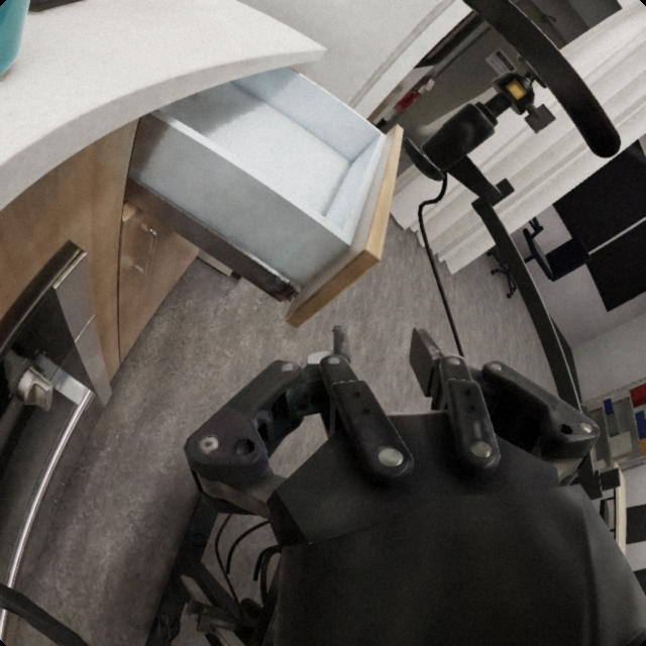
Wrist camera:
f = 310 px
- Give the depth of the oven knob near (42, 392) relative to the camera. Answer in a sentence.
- The range from the camera to the oven knob near (42, 392) is 18.6 centimetres.
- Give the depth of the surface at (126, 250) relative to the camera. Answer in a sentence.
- The range from the camera to the surface at (126, 250) is 35.8 centimetres.
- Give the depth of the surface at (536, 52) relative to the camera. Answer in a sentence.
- The range from the camera to the surface at (536, 52) is 12.5 centimetres.
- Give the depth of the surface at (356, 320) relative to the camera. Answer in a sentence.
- The range from the camera to the surface at (356, 320) is 147.4 centimetres.
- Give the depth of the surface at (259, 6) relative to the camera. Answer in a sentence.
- The range from the camera to the surface at (259, 6) is 41.3 centimetres.
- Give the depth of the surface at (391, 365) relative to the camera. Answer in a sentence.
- The range from the camera to the surface at (391, 365) is 148.2 centimetres.
